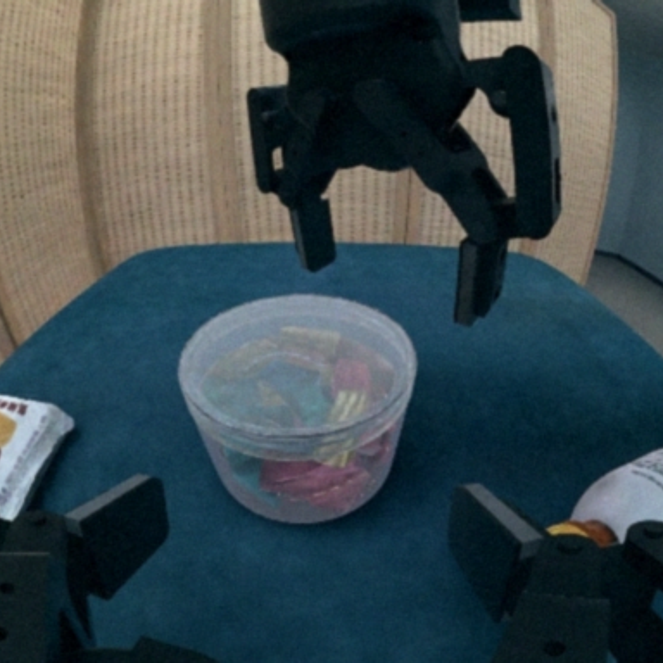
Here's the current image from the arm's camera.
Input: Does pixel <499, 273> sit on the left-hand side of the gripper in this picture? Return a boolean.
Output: False
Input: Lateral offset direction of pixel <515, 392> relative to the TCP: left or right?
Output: Right!
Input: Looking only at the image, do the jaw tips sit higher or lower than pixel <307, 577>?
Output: The jaw tips are higher in the image.
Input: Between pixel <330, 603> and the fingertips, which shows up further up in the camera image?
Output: In the camera image, the fingertips appear further up.
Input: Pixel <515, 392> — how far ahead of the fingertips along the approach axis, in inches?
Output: Something like 4.7 in.
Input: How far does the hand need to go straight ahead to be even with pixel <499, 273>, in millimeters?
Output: Approx. 19 mm.
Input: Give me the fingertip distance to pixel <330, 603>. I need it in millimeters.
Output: Approximately 56 mm.
